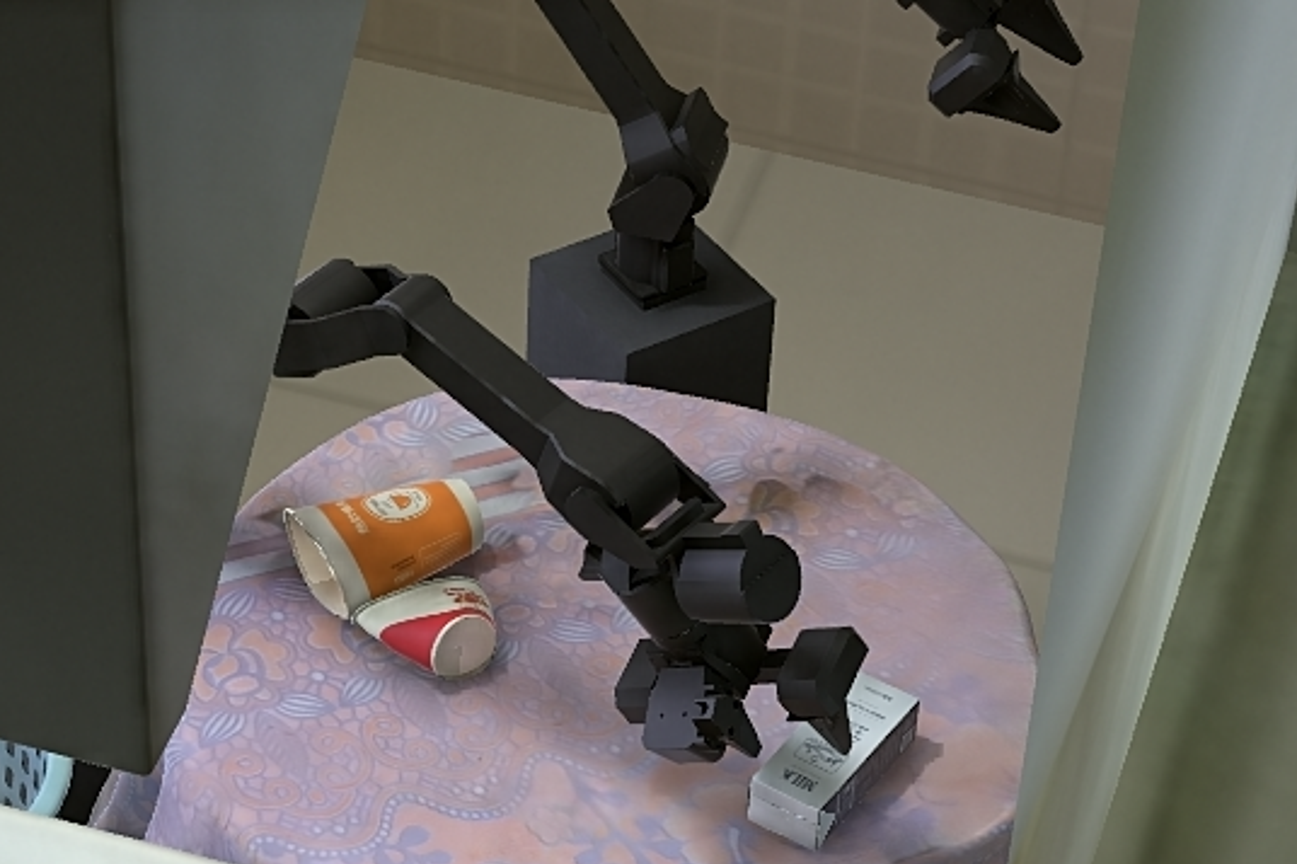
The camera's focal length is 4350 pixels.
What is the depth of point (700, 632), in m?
2.847
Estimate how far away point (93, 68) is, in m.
1.491
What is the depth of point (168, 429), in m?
1.651
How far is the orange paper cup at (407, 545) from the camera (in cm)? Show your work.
True size ~ 13.5 cm
Edges: (300, 567), (483, 530)
Size in the image = sqrt((483 - 300)**2 + (567 - 530)**2) = 187 px
Depth = focal length * true size / size in the image = 4350 * 13.5 / 187 = 314.0 cm
